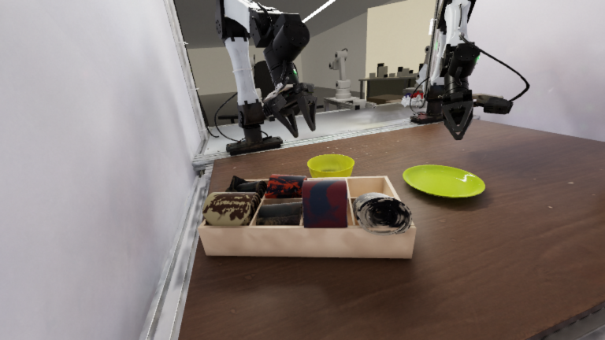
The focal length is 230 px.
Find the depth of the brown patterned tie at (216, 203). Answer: 339mm
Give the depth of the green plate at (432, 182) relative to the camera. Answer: 500mm
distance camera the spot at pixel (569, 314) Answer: 237mm
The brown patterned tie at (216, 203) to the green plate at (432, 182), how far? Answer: 448mm
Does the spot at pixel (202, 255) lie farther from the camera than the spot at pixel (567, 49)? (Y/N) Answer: N
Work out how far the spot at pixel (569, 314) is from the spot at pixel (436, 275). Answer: 122mm
